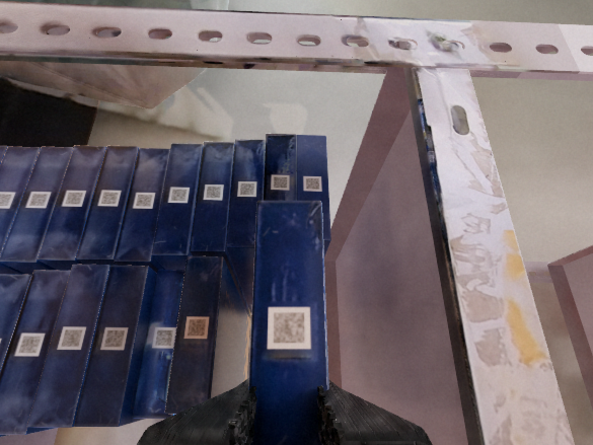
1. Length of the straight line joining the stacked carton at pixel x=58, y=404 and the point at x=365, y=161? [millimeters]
278 mm or so.
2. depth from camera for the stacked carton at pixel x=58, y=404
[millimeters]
The camera is 203 mm from the stacked carton at pixel x=58, y=404.
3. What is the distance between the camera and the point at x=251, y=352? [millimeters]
It's 117 mm away.
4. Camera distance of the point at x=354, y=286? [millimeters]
Close to 409 mm.
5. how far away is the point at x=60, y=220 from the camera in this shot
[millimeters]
255 mm.
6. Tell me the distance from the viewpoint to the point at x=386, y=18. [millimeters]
Somewhere near 187 mm.
